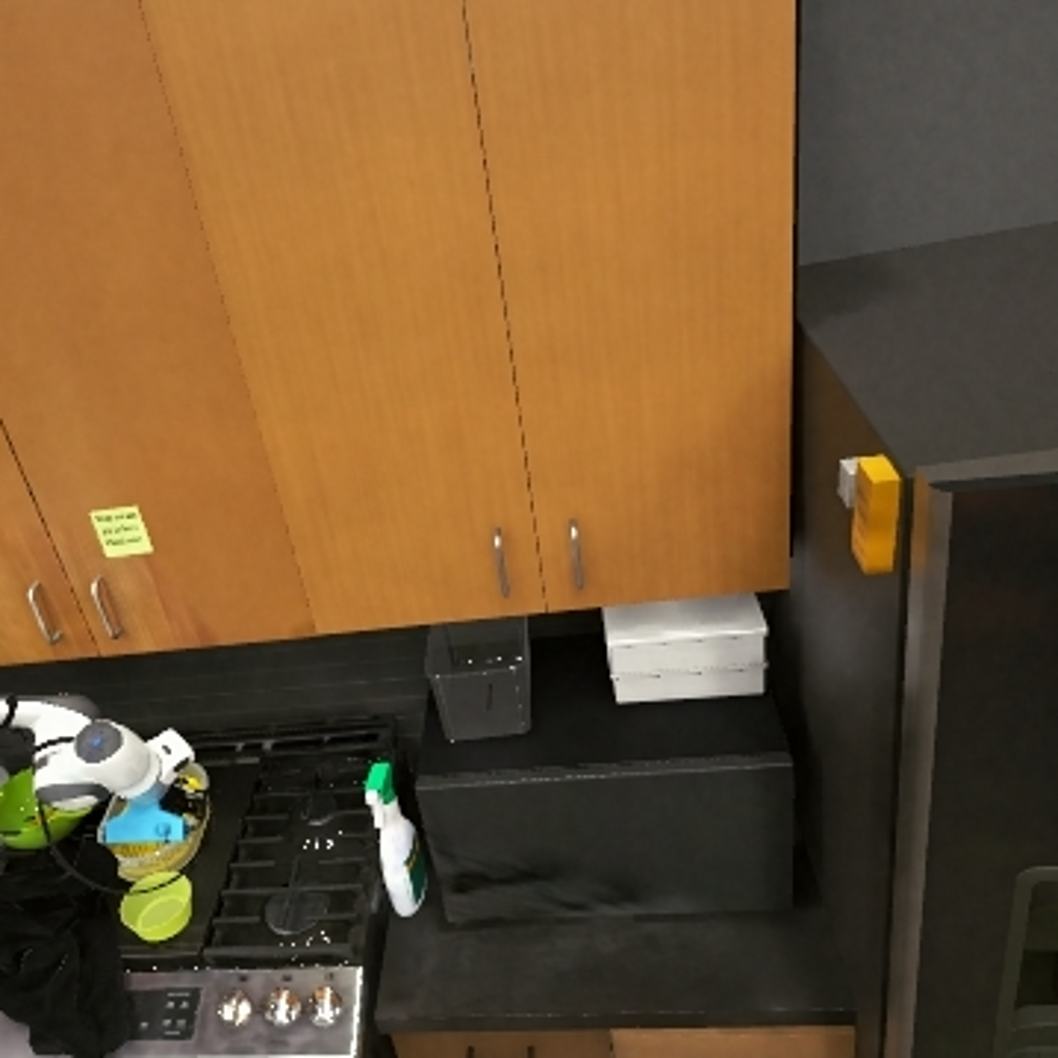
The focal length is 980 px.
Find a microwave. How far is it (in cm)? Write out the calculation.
Position in the image: (670, 847)
Edge pixels: (415, 781), (795, 766)
Size in the image = sqrt((795 - 415)^2 + (781 - 766)^2) = 380 px
Actual size ≈ 54.2 cm
Distance = focal length * actual size / size in the image = 980 * 54.2 / 380 = 139.8 cm
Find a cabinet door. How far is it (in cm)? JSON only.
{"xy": [390, 523], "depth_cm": 141.0}
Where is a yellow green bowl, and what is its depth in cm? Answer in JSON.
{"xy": [145, 918], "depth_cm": 164.8}
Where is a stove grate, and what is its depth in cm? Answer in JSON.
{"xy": [231, 894], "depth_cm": 165.4}
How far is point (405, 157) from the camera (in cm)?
115.0
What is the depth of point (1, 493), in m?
1.457
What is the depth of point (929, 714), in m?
0.896
